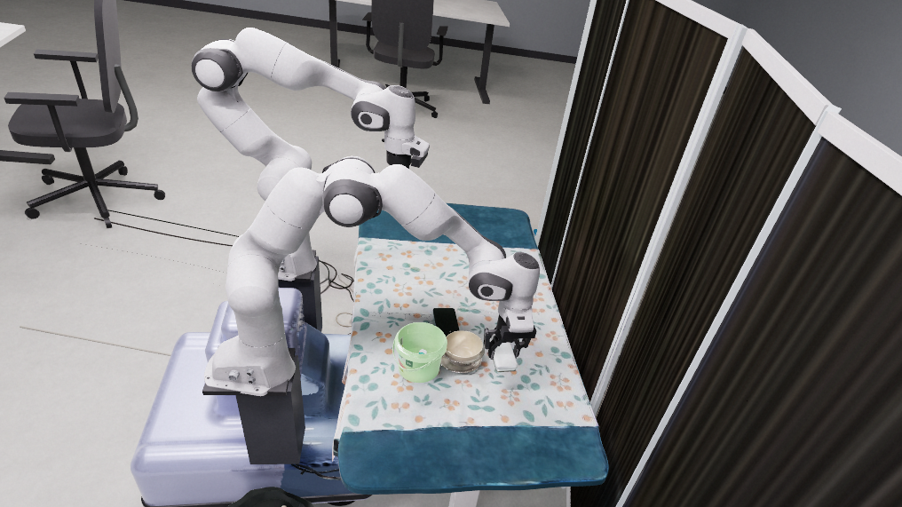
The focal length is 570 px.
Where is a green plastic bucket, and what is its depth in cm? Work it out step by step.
Position in the image: (407, 357)
Edges: (408, 380), (427, 323)
Apparent size = √((427 − 408)² + (380 − 323)²) = 60 px
Actual size ≈ 17.4 cm
Depth = focal length × actual size / apparent size = 570 × 17.4 / 60 = 165.3 cm
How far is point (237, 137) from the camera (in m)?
1.597
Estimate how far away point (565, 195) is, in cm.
298.5
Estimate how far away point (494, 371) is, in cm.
173.8
